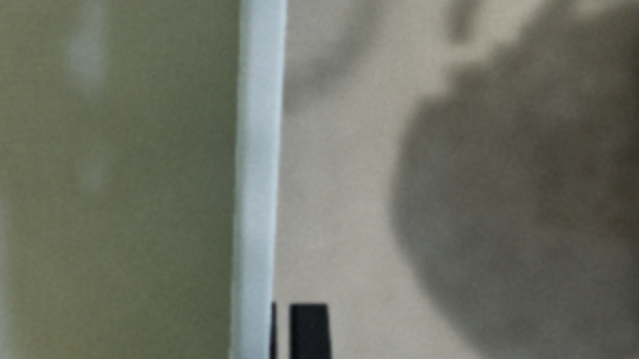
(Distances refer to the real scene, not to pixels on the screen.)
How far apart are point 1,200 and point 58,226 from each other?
2.0 cm

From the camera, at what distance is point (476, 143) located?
0.985 feet

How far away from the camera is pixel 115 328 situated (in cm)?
31.7

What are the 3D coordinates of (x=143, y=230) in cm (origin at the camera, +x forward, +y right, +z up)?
(30.2, -5.8, -1.7)

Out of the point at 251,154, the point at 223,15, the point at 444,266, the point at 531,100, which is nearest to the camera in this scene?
the point at 251,154

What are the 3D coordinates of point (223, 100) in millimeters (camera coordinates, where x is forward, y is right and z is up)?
(287, -30, 25)

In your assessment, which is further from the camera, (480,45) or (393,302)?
(393,302)

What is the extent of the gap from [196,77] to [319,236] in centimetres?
6.7

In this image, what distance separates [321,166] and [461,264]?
6.2 cm

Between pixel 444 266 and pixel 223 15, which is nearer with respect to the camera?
pixel 223 15

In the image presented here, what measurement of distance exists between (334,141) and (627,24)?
0.322ft

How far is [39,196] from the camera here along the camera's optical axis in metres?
0.293

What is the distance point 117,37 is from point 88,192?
0.172 ft

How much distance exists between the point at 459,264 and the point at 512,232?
2.1 cm

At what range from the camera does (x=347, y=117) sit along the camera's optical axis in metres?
0.291

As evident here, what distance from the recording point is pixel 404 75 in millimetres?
287

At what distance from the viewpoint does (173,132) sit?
0.950 ft

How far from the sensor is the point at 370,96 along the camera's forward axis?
289mm

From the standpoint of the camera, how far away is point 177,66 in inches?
11.06

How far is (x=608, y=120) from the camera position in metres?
0.303

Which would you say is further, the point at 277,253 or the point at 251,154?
the point at 277,253

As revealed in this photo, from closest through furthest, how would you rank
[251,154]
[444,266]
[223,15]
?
[251,154] < [223,15] < [444,266]

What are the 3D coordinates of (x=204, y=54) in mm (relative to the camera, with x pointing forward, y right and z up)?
(280, -35, 38)
